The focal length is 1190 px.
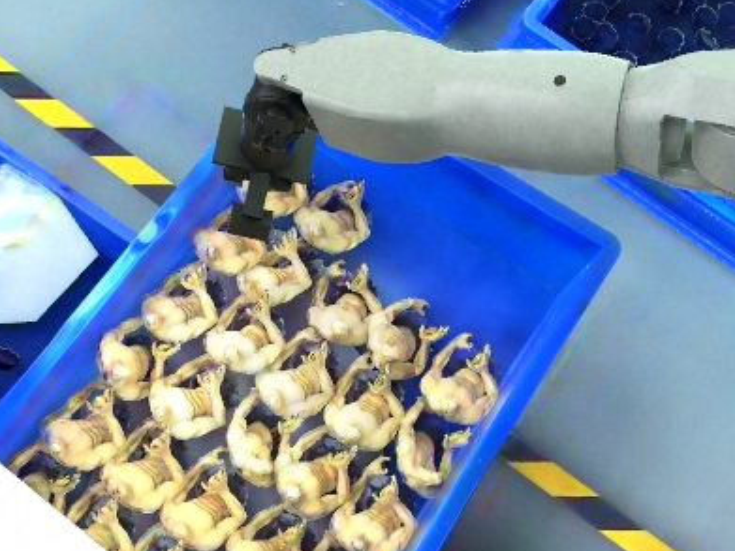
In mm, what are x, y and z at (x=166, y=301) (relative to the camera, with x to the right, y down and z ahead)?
(-223, 29, 1310)

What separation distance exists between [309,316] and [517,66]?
1.396ft

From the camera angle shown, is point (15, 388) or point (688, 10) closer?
point (15, 388)

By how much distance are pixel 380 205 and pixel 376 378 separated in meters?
0.263

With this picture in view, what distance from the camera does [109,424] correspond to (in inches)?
48.92

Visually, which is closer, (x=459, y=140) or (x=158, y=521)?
(x=459, y=140)

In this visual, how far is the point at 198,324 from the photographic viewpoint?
130.6cm

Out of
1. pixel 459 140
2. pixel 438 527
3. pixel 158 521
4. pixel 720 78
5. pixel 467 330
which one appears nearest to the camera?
pixel 720 78

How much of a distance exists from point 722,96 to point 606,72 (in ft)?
0.318

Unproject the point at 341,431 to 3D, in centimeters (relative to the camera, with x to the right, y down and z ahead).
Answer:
(-2.8, 16.7, 127.6)

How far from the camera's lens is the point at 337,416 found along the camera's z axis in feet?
4.210

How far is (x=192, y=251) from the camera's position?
4.568 feet

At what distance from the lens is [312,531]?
1289 millimetres

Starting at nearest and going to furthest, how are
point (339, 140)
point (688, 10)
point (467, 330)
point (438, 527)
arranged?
point (339, 140) → point (438, 527) → point (467, 330) → point (688, 10)

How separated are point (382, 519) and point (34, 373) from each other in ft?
1.287

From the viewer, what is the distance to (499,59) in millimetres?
1032

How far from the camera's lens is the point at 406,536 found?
1245 mm

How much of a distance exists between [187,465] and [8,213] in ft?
2.153

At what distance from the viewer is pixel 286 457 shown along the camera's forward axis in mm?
1252

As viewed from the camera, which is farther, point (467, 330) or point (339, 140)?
point (467, 330)

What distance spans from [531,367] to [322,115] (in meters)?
0.375

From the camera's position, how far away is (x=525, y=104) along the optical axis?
1006 millimetres

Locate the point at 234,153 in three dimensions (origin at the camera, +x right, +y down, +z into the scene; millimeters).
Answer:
(-138, -126, 1229)
